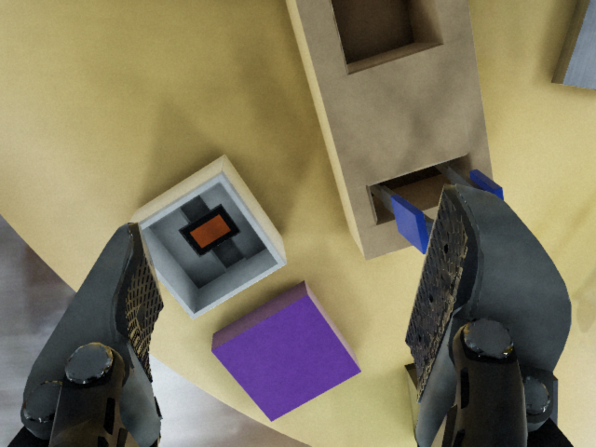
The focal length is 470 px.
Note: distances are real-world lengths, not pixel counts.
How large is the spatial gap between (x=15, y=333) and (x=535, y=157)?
46.80 inches

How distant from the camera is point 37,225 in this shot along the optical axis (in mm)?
251

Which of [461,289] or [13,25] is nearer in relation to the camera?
[461,289]

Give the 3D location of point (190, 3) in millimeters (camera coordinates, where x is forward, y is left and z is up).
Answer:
(221, 51, 104)

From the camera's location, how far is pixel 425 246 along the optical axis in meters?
0.185

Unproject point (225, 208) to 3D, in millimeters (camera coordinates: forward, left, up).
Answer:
(248, 38, 8)

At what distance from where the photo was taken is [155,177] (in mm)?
249

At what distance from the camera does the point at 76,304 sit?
10.2cm

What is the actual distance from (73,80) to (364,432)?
287 mm

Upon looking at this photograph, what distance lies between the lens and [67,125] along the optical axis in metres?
0.235

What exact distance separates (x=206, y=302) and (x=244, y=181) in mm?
68

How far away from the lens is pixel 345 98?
20.4cm

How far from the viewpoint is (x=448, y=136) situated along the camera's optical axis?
216 mm

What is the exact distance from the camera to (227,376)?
0.984 ft

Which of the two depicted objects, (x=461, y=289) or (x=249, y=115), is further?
(x=249, y=115)

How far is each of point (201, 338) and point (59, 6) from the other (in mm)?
193

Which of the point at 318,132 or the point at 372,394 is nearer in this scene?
the point at 318,132

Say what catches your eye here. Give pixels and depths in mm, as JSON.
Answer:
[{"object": "flat rectangular tile", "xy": [209, 233], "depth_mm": 251}, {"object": "cap", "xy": [288, 343], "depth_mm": 274}, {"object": "tin", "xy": [259, 253], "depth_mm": 258}]
